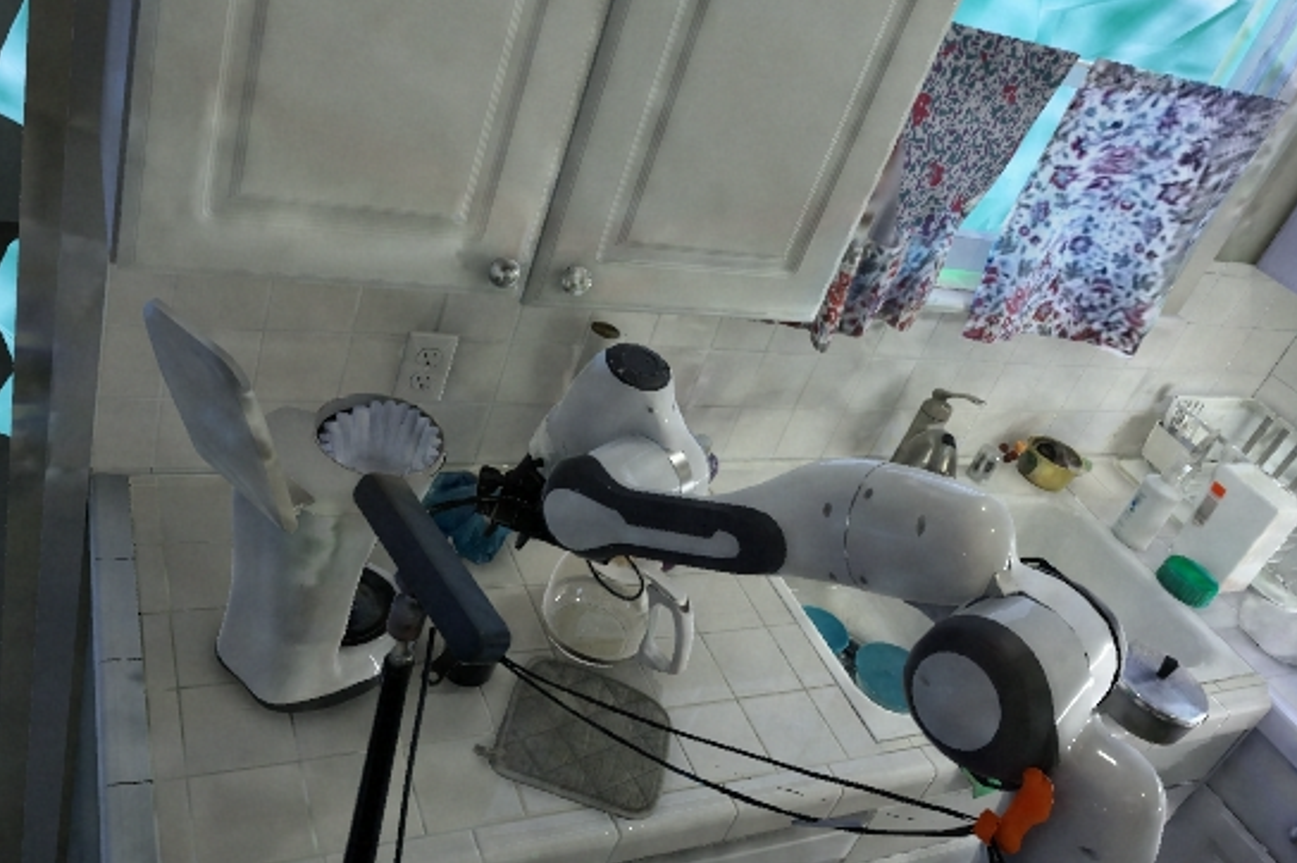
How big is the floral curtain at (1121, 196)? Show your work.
Actual size ≈ 47.7 cm
Edge pixels: (1037, 333), (1193, 81)
Apparent size = √((1193 - 1037)² + (333 - 81)²) = 296 px
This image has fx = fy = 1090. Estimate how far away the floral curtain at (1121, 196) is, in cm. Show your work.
Distance from the camera = focal length × actual size / apparent size = 1090 × 47.7 / 296 = 175.7 cm
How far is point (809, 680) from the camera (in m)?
1.491
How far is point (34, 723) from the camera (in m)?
1.595
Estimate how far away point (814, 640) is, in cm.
156.2
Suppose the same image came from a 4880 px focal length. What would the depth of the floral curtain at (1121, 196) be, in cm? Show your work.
Distance from the camera = focal length × actual size / apparent size = 4880 × 47.7 / 296 = 786.4 cm
